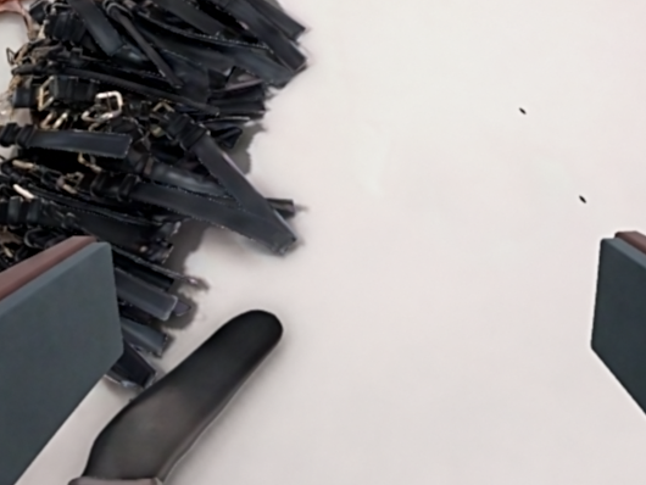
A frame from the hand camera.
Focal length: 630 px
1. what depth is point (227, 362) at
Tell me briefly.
About 40.1 cm.
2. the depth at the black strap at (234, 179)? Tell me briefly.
The black strap at (234, 179) sits about 46.8 cm away.
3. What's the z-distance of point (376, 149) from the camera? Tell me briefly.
Around 50.9 cm.
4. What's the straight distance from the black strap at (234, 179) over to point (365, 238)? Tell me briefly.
Straight line: 10.8 cm.
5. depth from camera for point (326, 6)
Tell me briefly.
The camera is 59.4 cm from point (326, 6).
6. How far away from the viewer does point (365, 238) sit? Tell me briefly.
About 47.2 cm.
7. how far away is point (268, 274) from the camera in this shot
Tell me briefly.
Somewhere near 46.2 cm.
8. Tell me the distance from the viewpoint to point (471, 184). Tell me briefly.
I'd estimate 48.9 cm.
